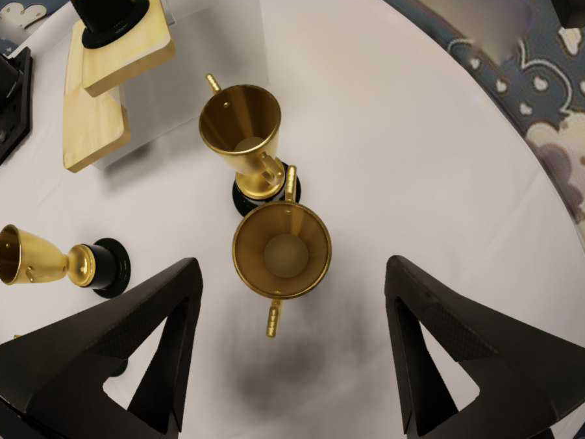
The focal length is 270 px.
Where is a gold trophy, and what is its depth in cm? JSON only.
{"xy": [279, 265], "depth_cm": 12.1}
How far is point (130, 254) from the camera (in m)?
0.175
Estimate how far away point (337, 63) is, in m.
0.223
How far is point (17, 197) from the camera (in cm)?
18.8
